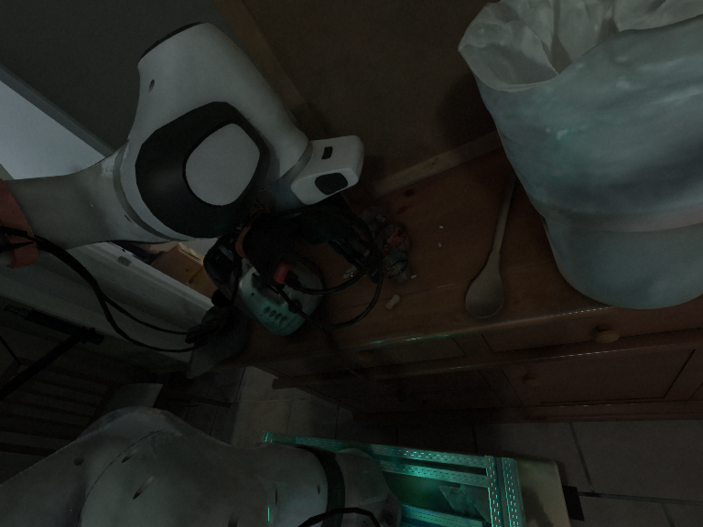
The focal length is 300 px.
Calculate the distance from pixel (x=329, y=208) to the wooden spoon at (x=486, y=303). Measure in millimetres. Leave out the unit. 291
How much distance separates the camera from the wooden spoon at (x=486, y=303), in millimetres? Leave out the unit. 447
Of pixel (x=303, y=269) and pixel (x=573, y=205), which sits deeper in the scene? pixel (x=303, y=269)
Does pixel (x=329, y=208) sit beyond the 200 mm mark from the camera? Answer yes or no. Yes
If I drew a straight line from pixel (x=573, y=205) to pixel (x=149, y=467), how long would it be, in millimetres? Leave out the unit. 409
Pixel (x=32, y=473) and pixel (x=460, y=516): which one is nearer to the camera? pixel (x=32, y=473)
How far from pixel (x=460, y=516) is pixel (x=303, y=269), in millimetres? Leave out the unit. 473
